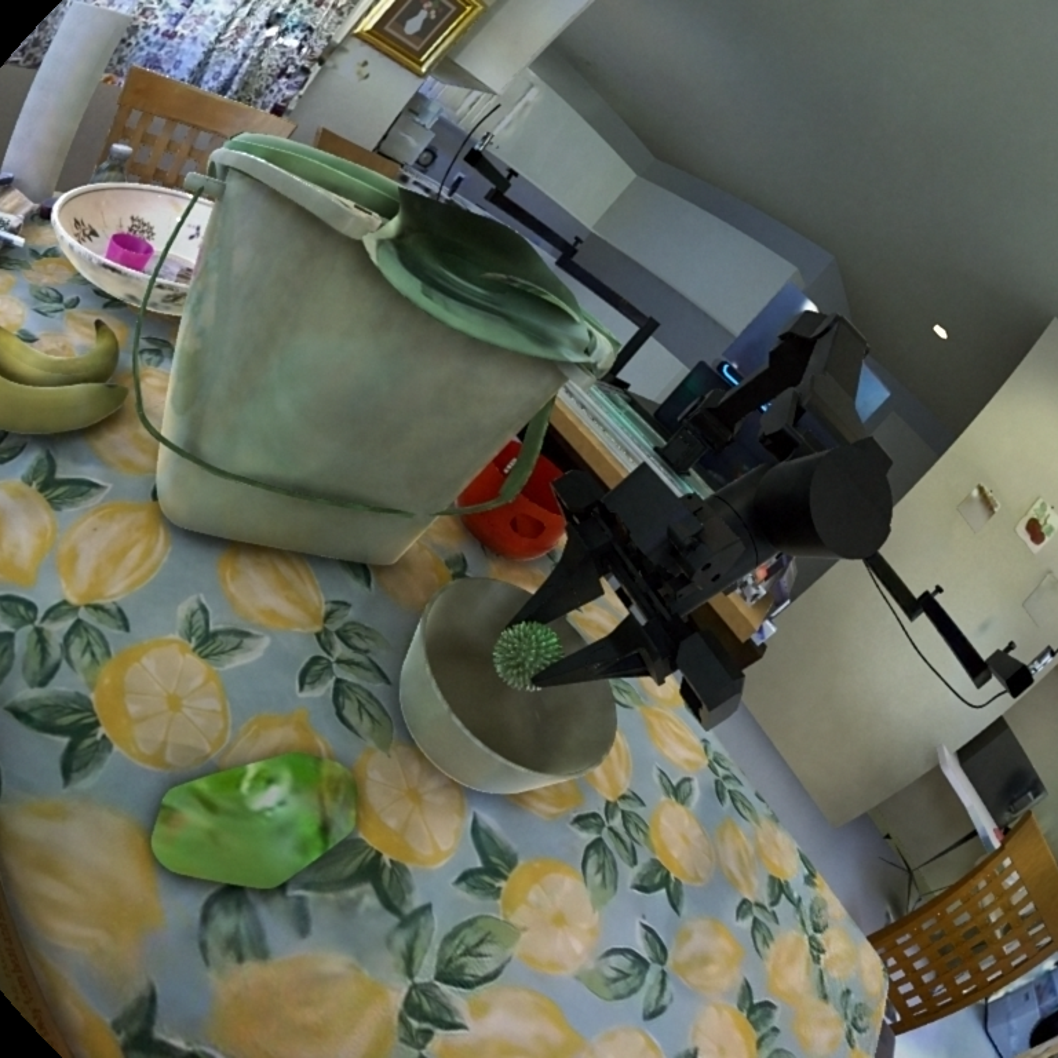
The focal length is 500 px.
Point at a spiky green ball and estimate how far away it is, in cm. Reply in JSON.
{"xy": [521, 657], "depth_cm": 28.9}
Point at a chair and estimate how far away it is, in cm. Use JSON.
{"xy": [1031, 846], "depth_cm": 54.9}
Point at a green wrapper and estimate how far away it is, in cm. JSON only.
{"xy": [302, 803], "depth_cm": 19.8}
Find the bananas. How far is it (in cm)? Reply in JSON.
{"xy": [22, 394], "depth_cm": 17.6}
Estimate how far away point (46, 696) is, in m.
0.136
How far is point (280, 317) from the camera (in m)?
0.172
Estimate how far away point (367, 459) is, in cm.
28.1
